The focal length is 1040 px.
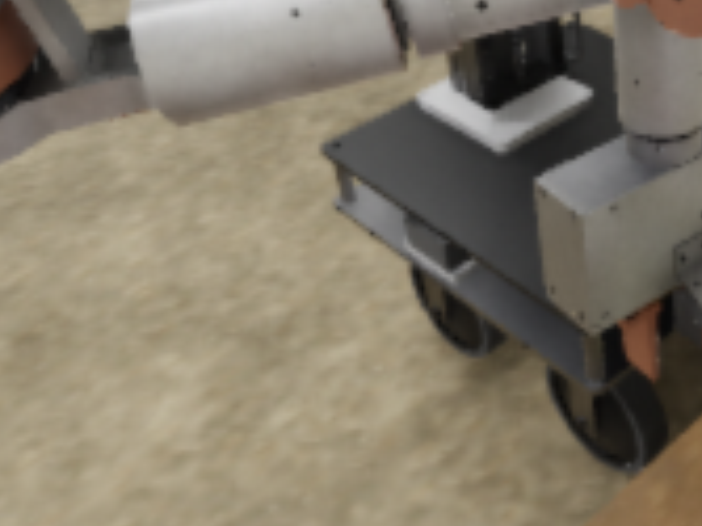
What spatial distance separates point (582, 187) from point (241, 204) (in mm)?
1543

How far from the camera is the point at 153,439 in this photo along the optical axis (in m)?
1.623

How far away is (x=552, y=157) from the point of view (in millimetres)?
1301

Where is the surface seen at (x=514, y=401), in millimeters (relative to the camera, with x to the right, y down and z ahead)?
(238, 199, 1514)

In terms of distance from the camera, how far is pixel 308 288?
1.807 m

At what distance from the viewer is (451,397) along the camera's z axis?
5.081 feet

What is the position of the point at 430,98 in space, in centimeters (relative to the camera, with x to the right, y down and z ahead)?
(11.0, -22.5, 143.9)

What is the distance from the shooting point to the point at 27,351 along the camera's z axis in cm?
183.4

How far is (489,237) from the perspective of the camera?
47.43 inches

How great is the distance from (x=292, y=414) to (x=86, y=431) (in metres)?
0.292

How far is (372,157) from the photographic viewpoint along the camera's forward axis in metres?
1.380

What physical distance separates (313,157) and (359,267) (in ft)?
1.216

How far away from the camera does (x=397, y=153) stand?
1377 millimetres

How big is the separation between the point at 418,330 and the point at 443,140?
1.293 feet

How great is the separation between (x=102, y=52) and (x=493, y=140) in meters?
0.902

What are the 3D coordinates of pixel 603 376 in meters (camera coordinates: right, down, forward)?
(0.273, 0.126, 1.123)

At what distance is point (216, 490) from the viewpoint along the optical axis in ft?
4.999
